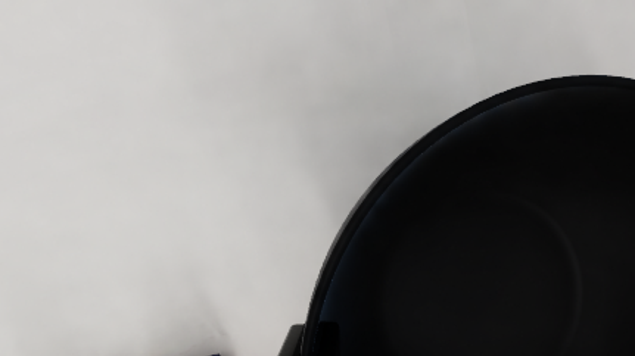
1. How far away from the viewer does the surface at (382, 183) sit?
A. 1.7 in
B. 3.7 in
B
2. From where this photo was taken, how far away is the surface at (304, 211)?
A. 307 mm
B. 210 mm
B
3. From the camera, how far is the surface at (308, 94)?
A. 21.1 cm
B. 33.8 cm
A
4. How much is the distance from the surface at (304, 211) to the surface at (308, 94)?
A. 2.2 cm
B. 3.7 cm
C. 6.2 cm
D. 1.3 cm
C
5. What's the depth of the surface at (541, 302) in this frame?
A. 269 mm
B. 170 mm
B
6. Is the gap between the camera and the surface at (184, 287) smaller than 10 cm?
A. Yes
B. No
B
